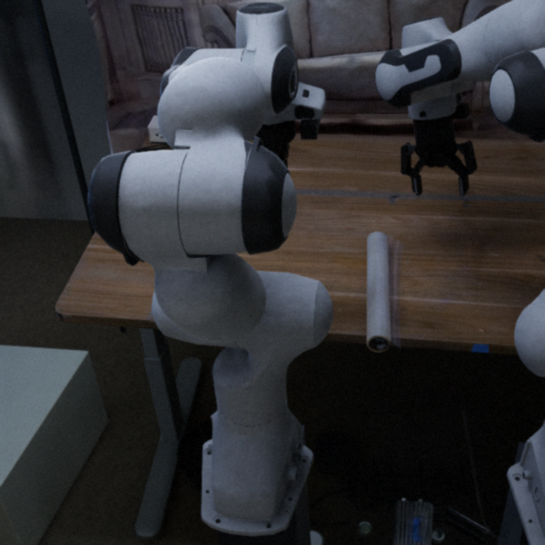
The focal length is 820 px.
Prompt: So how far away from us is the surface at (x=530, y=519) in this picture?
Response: About 1.25 m

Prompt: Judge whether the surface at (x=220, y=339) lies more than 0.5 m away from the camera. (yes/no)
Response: Yes

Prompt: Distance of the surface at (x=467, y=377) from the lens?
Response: About 2.64 m

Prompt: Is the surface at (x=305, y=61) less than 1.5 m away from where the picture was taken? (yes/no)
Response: No

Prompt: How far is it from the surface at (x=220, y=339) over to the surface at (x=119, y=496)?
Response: About 1.55 m

